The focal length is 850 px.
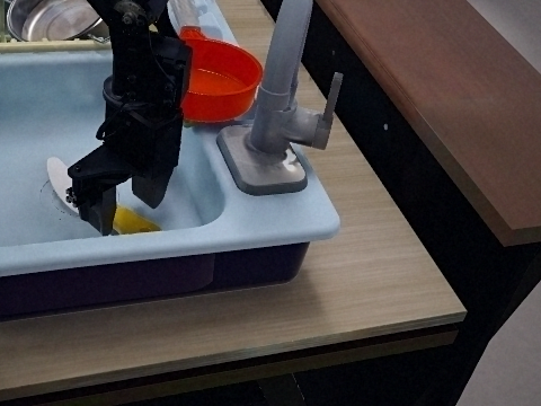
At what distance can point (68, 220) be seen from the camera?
634 millimetres

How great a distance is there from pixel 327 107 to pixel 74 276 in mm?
211

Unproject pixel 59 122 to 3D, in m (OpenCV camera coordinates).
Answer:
(-0.177, -0.068, 0.712)

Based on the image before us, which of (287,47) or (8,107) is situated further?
(8,107)

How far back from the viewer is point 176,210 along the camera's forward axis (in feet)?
2.17

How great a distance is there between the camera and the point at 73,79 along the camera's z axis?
703 mm

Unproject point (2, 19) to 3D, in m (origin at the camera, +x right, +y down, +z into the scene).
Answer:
(-0.248, -0.169, 0.783)

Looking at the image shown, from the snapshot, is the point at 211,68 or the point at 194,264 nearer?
the point at 194,264

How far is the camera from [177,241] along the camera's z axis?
1.816ft

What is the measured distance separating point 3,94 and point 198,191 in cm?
18.4

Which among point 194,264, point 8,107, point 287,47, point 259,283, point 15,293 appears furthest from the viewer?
point 8,107

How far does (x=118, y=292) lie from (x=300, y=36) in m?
0.21

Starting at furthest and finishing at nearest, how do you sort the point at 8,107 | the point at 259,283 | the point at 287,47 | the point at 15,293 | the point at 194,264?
the point at 8,107
the point at 259,283
the point at 194,264
the point at 15,293
the point at 287,47

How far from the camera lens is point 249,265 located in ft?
2.02

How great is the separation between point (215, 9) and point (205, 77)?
0.400 feet

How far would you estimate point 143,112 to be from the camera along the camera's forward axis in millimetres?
544

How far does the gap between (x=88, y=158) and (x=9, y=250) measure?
0.278 feet

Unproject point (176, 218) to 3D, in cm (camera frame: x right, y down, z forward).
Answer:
(-7.2, 1.2, 65.4)

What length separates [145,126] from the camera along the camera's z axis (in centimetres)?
54.2

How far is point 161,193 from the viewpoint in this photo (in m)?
0.63

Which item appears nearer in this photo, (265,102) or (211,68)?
(265,102)

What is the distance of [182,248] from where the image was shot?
553mm

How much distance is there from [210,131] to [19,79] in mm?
167
